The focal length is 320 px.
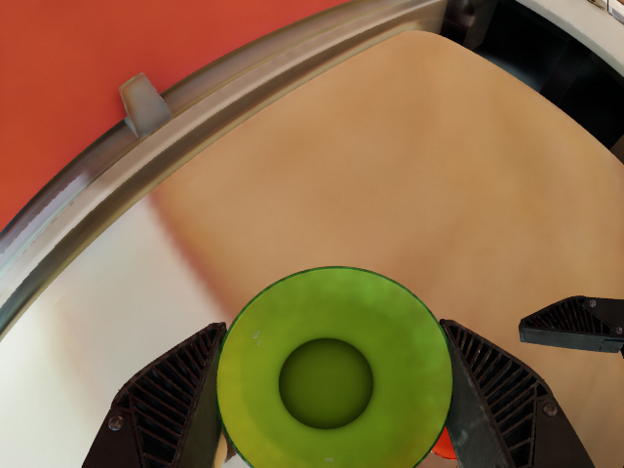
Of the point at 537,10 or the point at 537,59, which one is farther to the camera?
the point at 537,59

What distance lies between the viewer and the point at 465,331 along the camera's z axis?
0.094 m

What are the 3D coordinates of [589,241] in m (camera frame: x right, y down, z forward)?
(0.399, 0.011, 0.336)

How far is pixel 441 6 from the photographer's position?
2.081 ft

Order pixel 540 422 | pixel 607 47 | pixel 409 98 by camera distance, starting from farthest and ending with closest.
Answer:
pixel 607 47 → pixel 409 98 → pixel 540 422

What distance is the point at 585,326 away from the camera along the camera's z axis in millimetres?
129

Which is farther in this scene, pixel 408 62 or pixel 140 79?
pixel 408 62

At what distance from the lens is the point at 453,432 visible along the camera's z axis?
79 millimetres

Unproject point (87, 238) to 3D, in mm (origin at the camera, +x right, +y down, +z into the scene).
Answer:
(-291, 6, 342)

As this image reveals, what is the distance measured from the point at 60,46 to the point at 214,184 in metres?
0.239

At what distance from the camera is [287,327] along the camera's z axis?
0.133 meters

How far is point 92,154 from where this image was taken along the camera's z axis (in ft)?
1.075

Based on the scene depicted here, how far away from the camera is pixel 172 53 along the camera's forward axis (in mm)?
309

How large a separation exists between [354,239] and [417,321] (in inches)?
9.15

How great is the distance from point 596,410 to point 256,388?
413mm

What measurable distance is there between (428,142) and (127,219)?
0.403 meters

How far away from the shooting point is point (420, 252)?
329 millimetres
